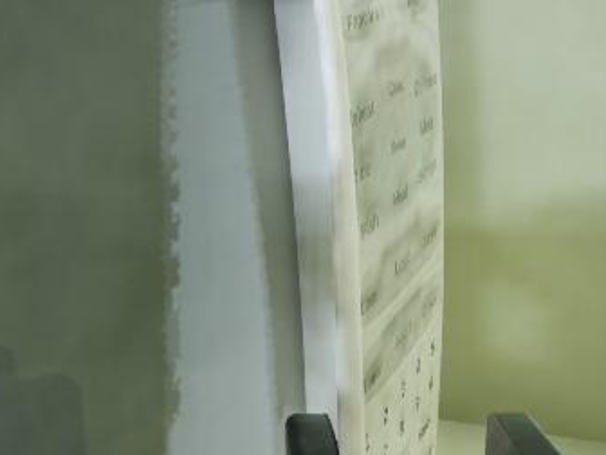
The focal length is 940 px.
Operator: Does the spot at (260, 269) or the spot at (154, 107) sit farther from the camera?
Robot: the spot at (260, 269)
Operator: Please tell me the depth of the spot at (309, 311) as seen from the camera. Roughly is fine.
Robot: approximately 22 centimeters
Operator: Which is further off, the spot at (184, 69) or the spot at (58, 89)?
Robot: the spot at (184, 69)
